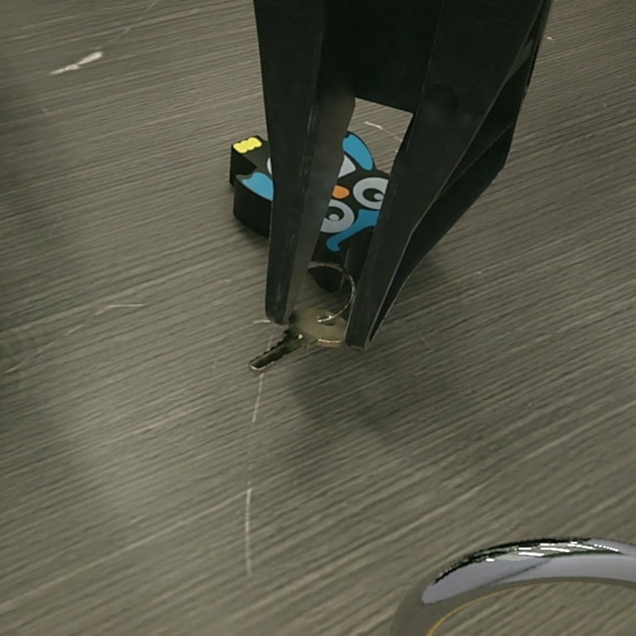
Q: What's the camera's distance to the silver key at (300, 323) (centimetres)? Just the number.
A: 30
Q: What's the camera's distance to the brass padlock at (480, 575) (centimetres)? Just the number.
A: 17
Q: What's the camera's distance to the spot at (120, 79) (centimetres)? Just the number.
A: 43
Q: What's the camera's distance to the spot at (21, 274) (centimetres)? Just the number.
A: 35
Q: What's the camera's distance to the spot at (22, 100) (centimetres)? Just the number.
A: 41
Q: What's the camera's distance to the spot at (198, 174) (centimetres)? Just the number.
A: 39
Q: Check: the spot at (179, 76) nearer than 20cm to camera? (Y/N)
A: N
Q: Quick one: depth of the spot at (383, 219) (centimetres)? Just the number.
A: 27
